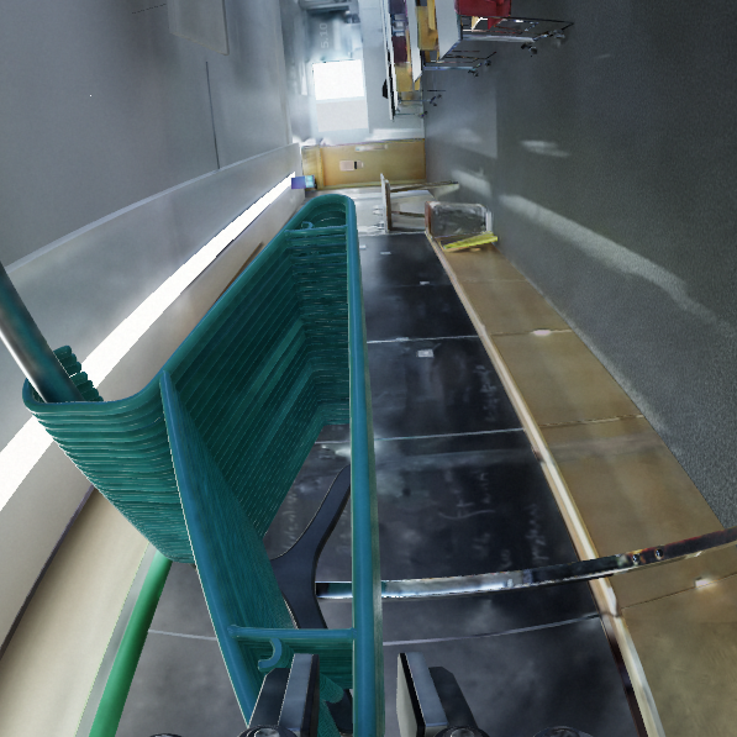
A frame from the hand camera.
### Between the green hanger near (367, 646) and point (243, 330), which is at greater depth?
point (243, 330)

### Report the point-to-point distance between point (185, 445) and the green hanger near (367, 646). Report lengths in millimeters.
142 millimetres

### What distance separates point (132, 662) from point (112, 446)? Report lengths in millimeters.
1437 millimetres

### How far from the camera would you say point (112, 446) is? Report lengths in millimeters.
276 millimetres

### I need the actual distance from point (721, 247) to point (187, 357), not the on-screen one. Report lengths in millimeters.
1944 millimetres

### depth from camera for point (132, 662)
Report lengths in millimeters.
1218 millimetres

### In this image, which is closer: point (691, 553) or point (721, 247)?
point (691, 553)

